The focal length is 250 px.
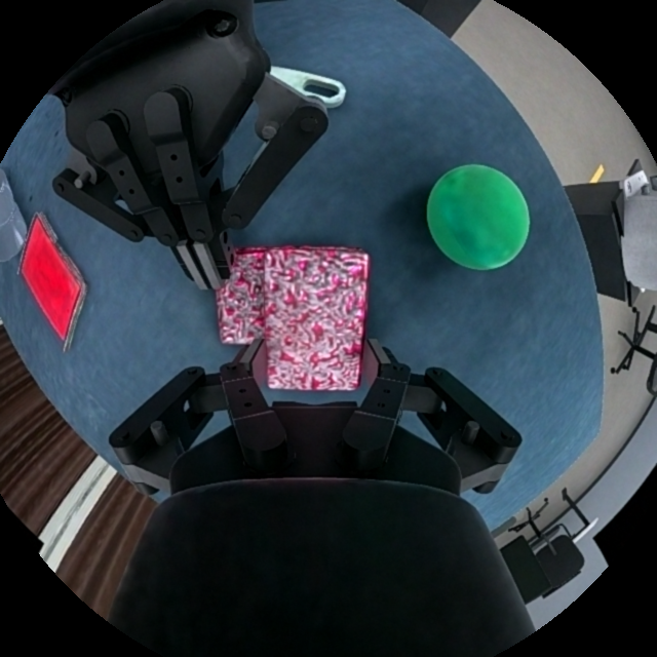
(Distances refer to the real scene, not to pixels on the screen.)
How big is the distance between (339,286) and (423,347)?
0.084m

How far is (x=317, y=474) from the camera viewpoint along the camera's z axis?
0.186 feet

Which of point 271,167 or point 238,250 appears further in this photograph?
point 238,250

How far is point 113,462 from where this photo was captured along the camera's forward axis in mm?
211

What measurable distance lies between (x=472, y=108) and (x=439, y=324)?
181 mm

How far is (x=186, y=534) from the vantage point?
0.020 meters

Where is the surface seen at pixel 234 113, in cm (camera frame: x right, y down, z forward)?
(-2.9, -6.7, 5.5)

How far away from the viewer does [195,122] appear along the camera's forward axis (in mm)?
53

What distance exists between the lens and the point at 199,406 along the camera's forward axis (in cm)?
10.2

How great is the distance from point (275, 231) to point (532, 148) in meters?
0.235

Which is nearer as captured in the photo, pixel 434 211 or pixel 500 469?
pixel 500 469

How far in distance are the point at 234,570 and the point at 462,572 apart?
2.4 cm

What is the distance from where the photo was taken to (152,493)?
0.198 ft

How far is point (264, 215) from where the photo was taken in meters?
0.145

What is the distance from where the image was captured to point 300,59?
10.7 cm

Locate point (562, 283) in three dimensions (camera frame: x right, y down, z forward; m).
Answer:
(0.227, -0.043, 0.169)
